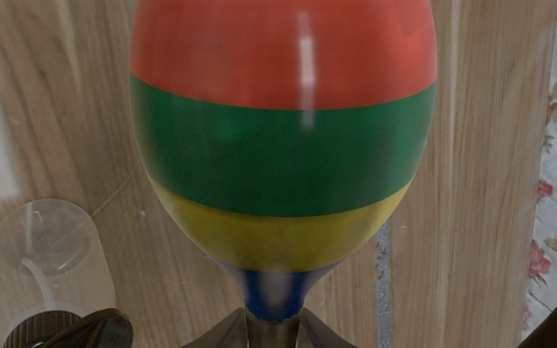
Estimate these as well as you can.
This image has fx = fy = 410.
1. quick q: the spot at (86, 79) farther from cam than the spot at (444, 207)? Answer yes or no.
no
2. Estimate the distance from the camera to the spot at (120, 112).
About 0.279m.
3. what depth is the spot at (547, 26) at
Somewhere near 0.479m.
